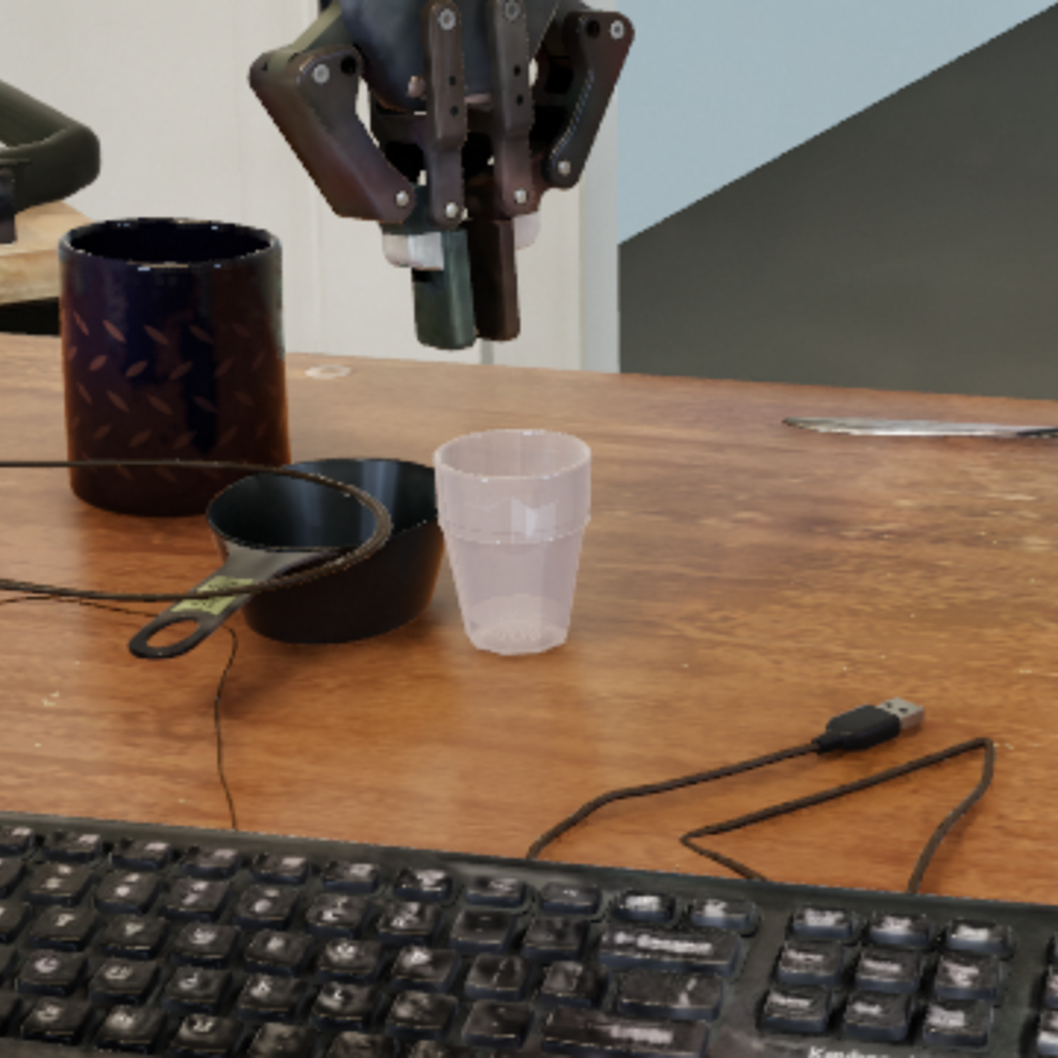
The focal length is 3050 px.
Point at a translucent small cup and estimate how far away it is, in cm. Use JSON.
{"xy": [527, 518], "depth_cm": 96.4}
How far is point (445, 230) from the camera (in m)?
0.928
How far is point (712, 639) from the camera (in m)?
1.001
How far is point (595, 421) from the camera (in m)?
1.220
